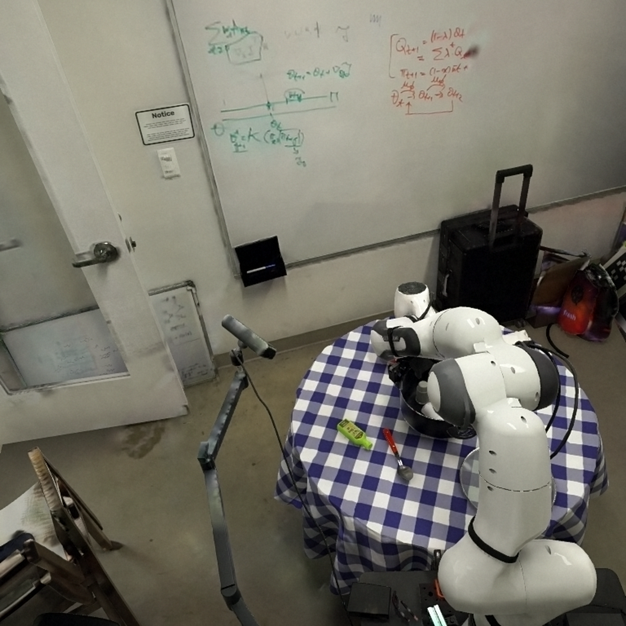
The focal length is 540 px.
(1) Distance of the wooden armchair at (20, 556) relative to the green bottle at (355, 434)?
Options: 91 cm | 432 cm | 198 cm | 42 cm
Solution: 91 cm
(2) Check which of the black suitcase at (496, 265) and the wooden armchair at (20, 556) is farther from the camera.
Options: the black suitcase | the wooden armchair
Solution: the black suitcase
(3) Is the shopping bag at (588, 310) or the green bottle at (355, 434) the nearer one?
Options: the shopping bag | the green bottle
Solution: the green bottle
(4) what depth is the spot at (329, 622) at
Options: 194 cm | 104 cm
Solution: 194 cm
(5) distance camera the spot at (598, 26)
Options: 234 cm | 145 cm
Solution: 234 cm
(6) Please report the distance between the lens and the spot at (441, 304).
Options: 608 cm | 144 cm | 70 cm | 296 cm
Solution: 296 cm
